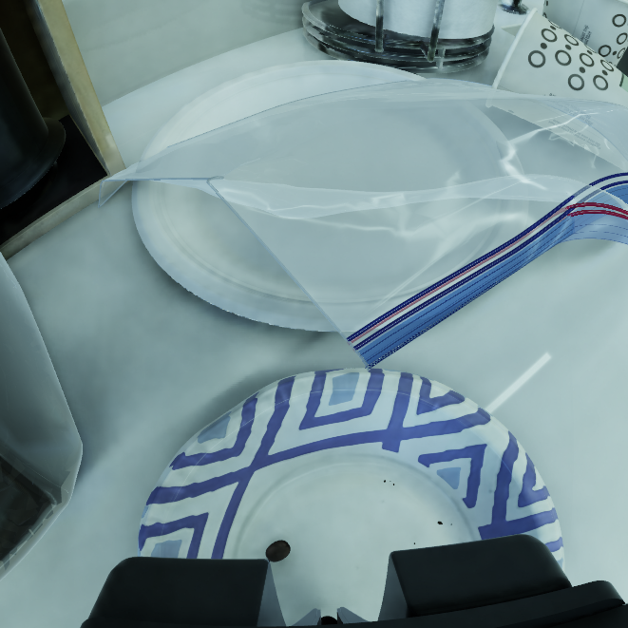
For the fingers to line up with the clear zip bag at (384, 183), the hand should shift 0.020 m right.
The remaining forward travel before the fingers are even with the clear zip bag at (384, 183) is 0.056 m.
